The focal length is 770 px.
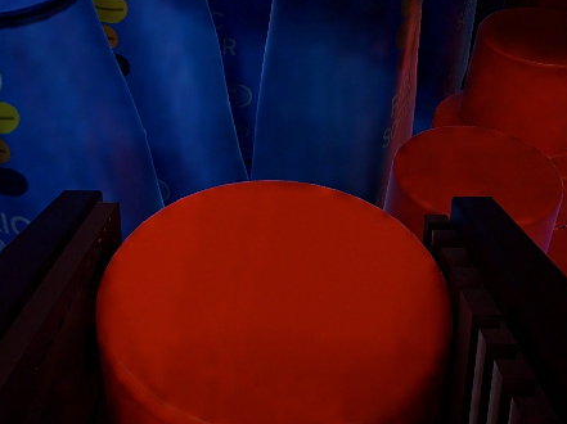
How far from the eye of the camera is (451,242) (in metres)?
0.068

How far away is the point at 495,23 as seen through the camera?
6.85 inches

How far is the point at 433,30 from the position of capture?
271 mm

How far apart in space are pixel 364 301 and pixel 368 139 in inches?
6.13

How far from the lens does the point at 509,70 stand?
165 millimetres

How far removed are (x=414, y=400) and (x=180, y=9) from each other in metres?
0.167

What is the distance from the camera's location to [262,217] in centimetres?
6.8

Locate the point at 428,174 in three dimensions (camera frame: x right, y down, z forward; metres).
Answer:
(0.024, -0.006, 0.130)

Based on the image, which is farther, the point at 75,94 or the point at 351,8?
the point at 351,8

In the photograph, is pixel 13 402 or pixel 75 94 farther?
pixel 75 94

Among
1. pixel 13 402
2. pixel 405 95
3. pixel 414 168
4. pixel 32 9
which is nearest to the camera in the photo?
pixel 13 402

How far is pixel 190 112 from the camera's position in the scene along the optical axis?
0.216 m

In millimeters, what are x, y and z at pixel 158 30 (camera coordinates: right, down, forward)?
(-33, -48, 201)

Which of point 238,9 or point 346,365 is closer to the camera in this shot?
point 346,365

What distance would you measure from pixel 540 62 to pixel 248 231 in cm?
11.5

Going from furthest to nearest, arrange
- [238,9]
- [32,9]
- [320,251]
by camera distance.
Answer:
[238,9]
[32,9]
[320,251]

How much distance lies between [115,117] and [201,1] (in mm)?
57

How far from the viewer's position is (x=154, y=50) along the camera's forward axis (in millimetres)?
203

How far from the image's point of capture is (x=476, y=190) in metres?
0.127

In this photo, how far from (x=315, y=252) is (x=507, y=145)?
0.083 meters

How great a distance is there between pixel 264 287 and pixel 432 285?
14 millimetres

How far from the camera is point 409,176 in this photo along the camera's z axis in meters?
0.129

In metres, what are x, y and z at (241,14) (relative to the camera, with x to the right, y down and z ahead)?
(-0.014, -0.066, 0.253)
